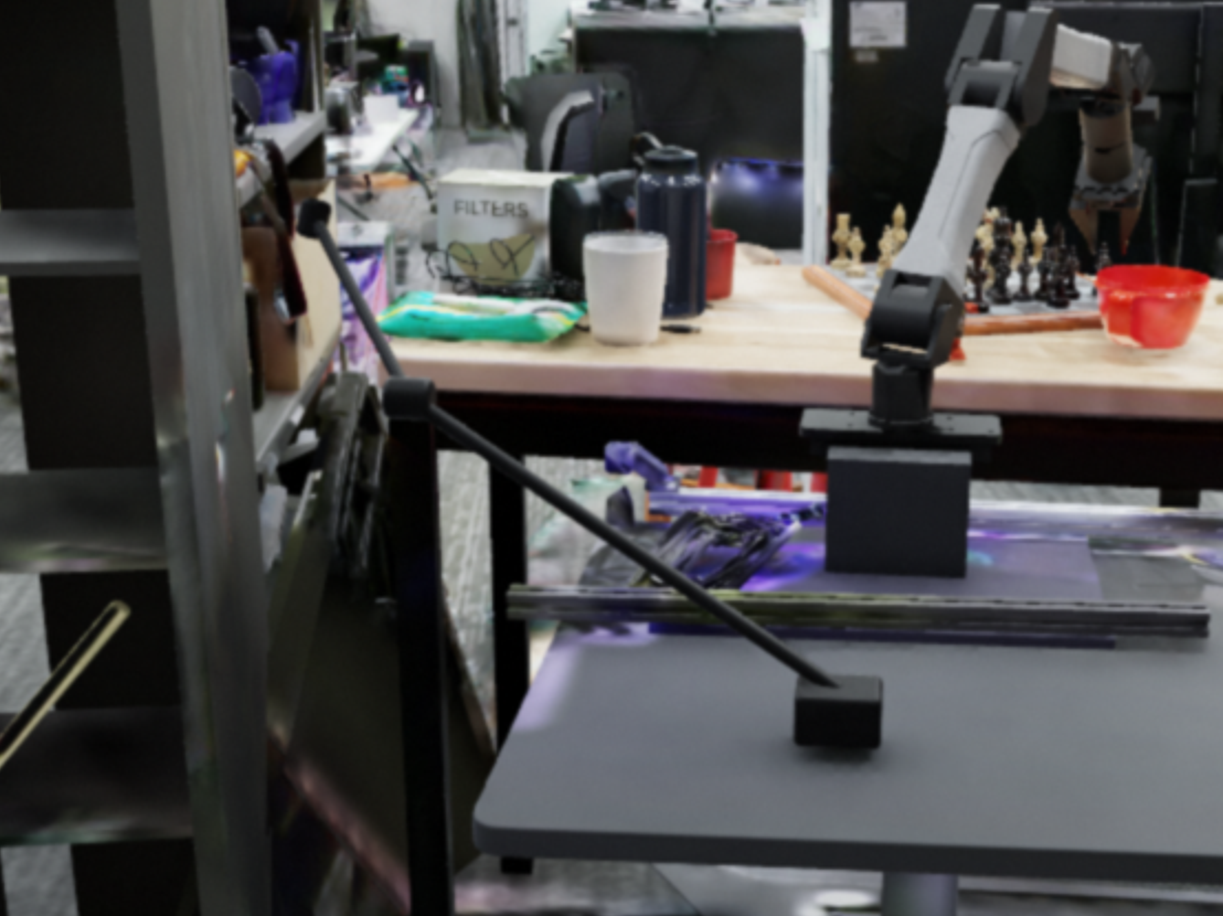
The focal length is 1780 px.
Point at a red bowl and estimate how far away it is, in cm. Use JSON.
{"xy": [1175, 299], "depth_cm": 214.1}
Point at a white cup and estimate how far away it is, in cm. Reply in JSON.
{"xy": [628, 268], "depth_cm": 209.3}
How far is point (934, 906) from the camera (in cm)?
187.1
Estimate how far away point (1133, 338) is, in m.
2.145
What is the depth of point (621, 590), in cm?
166.0
